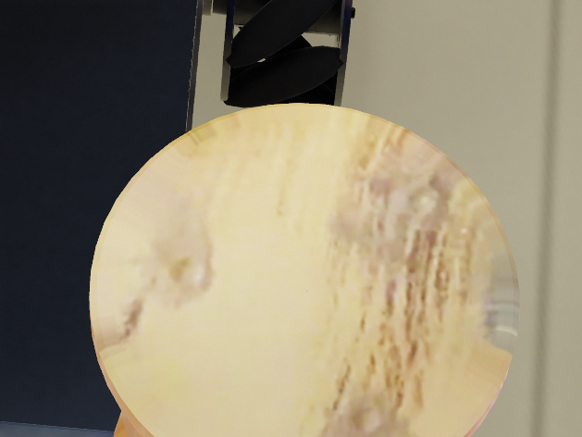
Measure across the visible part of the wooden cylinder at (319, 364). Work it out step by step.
True span ≈ 8.7 cm
Edges: (110, 390), (516, 340)
Span in pixels = √((516 - 110)² + (390 - 340)²) = 409 px
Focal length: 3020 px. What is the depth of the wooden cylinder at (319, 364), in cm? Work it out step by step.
Distance = focal length · true span / span in pixels = 3020 · 8.7 / 409 = 64.2 cm
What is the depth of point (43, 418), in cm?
124.1
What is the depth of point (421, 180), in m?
0.657
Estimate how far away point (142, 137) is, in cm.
129.6
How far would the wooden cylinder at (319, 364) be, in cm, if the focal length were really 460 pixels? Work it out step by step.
Distance = focal length · true span / span in pixels = 460 · 8.7 / 409 = 9.8 cm
